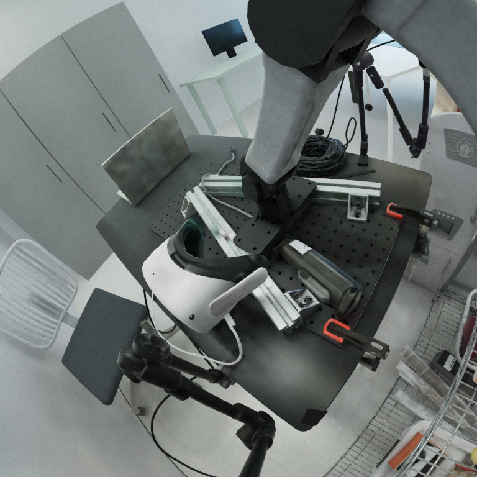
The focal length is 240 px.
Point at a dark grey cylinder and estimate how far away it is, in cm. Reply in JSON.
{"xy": [335, 287], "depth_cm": 34.2}
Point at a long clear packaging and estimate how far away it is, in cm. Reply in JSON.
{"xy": [410, 359], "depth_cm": 65.9}
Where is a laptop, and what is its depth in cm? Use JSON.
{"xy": [153, 164], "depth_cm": 80.8}
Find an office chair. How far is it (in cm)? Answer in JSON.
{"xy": [104, 343], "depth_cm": 86.4}
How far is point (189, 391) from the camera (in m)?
0.200
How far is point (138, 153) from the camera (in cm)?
72.9
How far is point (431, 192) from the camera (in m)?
0.597
